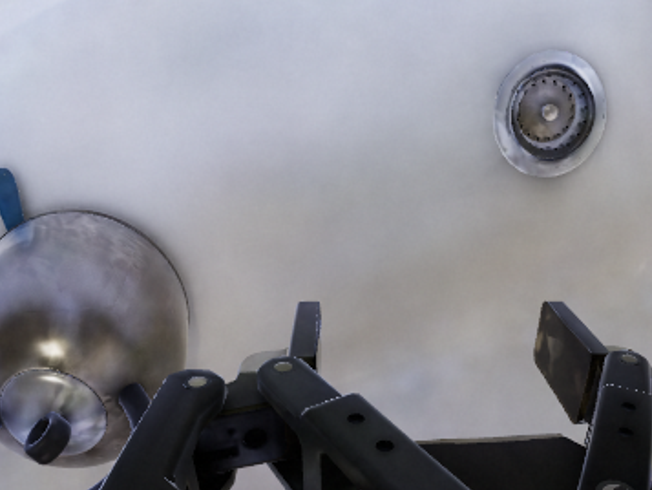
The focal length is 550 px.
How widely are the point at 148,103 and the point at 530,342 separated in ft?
1.313

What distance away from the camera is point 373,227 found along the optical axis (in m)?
0.460

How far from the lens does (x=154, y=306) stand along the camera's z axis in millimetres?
367

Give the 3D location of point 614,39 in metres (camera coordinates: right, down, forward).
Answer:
(0.248, -0.189, 0.418)

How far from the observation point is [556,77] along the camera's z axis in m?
0.442

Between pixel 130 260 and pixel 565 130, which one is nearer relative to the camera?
pixel 130 260

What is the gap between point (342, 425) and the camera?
90mm

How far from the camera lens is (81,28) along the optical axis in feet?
1.170

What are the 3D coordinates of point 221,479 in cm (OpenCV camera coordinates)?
(-2.4, 5.2, 11.3)

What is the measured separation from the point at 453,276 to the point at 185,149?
0.849 ft

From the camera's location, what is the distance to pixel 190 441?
9.5 centimetres

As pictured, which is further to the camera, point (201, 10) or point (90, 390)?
point (201, 10)

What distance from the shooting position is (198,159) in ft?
1.358

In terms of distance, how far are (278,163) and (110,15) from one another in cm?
17.2

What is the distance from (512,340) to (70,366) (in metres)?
0.392

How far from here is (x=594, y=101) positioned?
440 millimetres

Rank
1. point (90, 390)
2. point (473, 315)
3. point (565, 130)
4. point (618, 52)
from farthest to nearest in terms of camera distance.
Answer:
point (473, 315)
point (565, 130)
point (618, 52)
point (90, 390)
